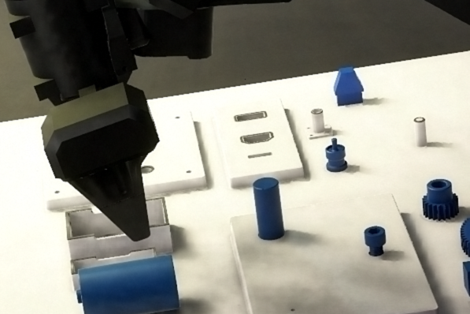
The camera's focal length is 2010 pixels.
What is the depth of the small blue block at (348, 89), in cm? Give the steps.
True span ≈ 2.7 cm
Endpoints: (345, 67), (350, 104)
Apparent span = √((350 − 345)² + (104 − 67)²) = 37 px
Distance = focal length × true span / apparent span = 2010 × 2.7 / 37 = 146.7 cm
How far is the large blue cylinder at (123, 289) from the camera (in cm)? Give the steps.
True span ≈ 6.1 cm
Endpoints: (77, 297), (176, 281)
Apparent span = √((176 − 77)² + (297 − 281)²) = 100 px
Distance = focal length × true span / apparent span = 2010 × 6.1 / 100 = 122.6 cm
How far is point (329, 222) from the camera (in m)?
1.26
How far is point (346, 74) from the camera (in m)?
1.43
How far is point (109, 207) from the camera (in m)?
1.16
